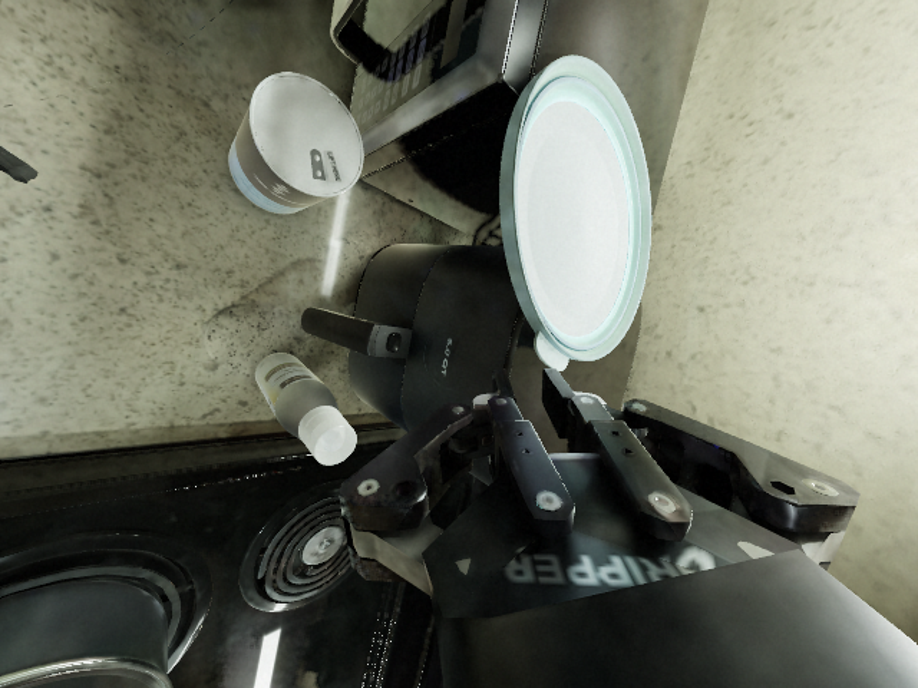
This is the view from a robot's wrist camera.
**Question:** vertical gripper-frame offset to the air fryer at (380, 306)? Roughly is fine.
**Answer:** Up: 1 centimeter

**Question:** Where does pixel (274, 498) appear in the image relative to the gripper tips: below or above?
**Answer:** Below

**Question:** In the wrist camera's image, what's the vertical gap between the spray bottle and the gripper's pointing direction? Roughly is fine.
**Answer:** Down: 5 centimeters

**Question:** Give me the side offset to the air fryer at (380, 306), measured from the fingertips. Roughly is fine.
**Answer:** Left: 14 centimeters

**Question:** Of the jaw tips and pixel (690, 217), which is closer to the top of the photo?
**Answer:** Pixel (690, 217)

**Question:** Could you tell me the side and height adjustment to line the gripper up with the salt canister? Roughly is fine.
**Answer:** Left: 18 centimeters and up: 15 centimeters

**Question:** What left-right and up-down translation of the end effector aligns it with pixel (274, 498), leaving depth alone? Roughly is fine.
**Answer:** Left: 27 centimeters and down: 22 centimeters

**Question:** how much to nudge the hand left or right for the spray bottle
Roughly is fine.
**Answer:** Left: 19 centimeters

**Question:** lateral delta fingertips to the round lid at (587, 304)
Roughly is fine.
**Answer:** Right: 8 centimeters

